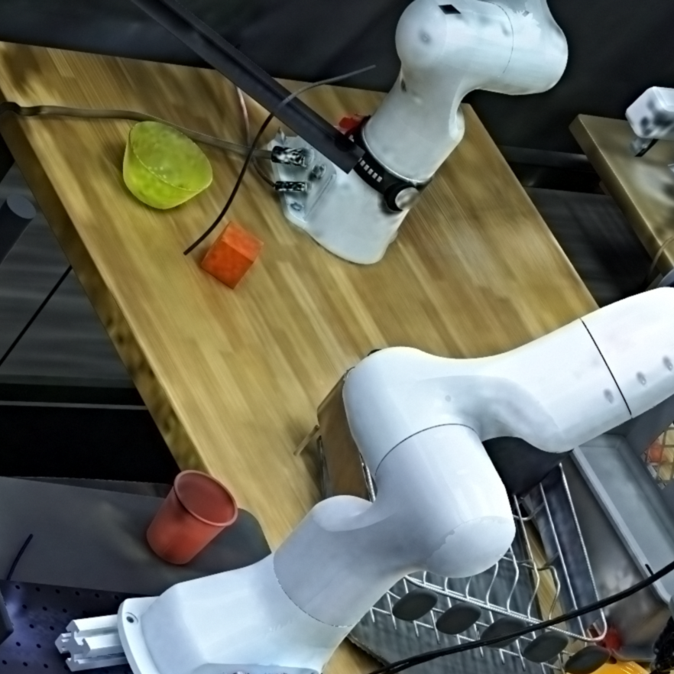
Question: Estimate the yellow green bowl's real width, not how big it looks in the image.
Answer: 0.11 m

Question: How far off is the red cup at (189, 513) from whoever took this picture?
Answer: 3.46 m

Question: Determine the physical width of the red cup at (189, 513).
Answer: 0.07 m

